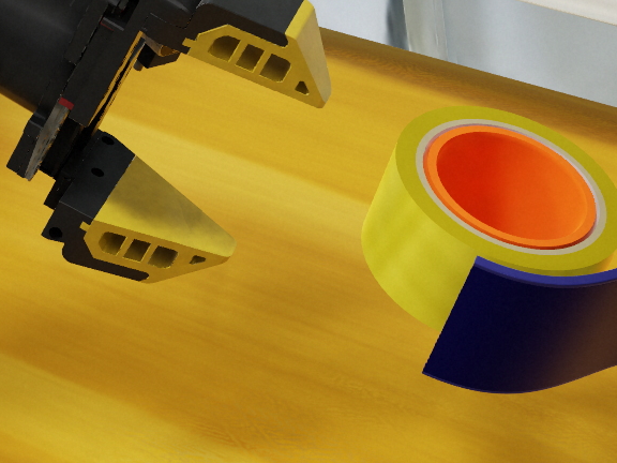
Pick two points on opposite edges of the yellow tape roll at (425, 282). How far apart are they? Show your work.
True span ≈ 10.6 cm
Edges: (362, 248), (596, 161)
Span in the image = sqrt((596 - 362)^2 + (248 - 161)^2) = 250 px
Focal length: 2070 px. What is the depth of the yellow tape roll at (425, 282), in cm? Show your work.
Distance = focal length * true span / span in the image = 2070 * 10.6 / 250 = 87.8 cm
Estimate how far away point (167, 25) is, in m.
0.793
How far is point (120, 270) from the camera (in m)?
0.868
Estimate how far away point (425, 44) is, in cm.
195.6
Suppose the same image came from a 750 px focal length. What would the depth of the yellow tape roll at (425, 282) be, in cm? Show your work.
Distance = focal length * true span / span in the image = 750 * 10.6 / 250 = 31.8 cm
